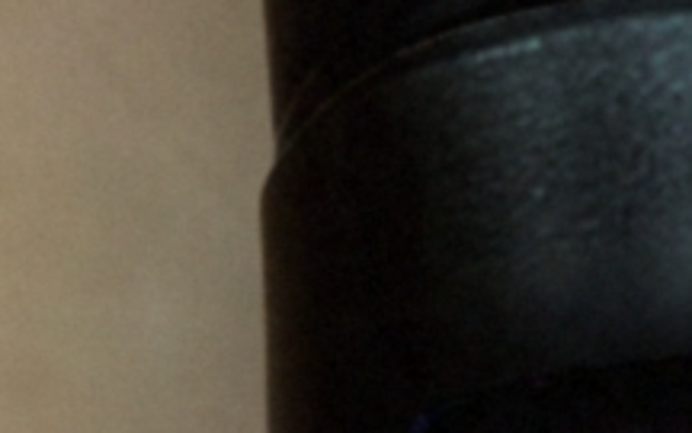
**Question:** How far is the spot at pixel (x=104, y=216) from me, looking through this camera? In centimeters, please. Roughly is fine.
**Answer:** 22 centimeters

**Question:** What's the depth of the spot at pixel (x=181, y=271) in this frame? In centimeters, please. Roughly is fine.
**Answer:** 22 centimeters

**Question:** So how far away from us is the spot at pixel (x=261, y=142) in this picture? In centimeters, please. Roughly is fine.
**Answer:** 22 centimeters

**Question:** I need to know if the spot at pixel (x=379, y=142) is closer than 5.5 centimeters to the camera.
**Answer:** no

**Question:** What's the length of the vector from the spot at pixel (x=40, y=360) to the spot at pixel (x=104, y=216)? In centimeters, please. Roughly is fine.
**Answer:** 2 centimeters

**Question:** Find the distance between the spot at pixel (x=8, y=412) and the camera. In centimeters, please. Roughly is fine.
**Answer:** 23 centimeters

